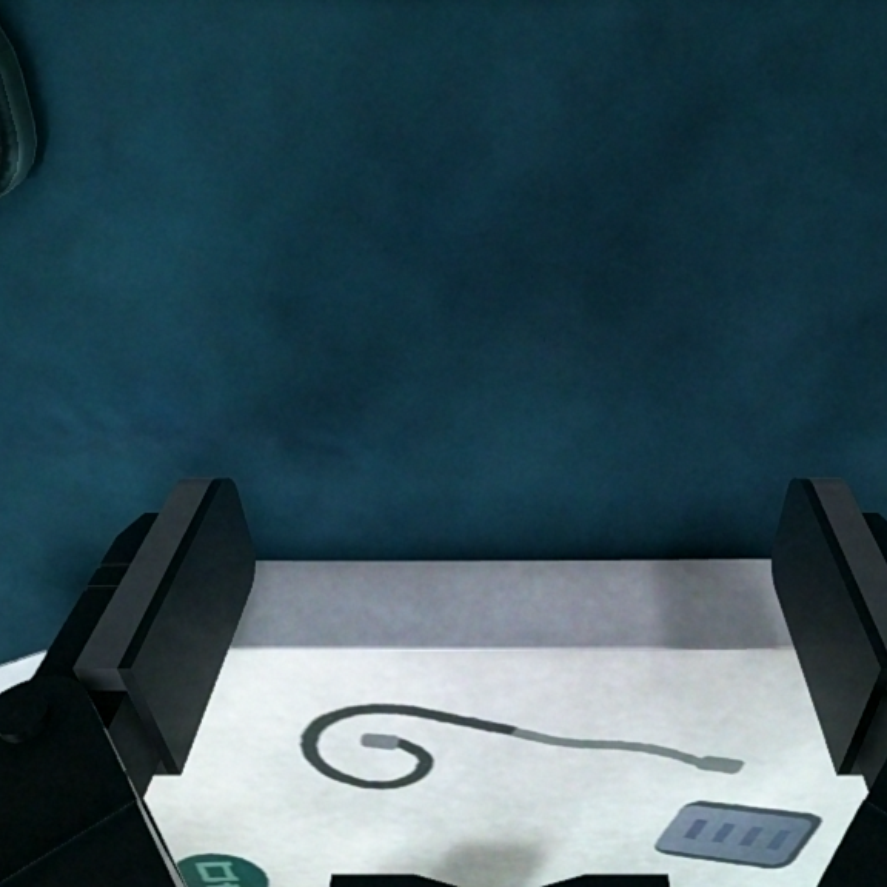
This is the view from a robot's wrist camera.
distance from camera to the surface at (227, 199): 11.8 centimetres.
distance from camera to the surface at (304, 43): 10.6 centimetres.
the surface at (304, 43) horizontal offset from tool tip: 2.7 centimetres left.
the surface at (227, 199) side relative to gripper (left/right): Left.
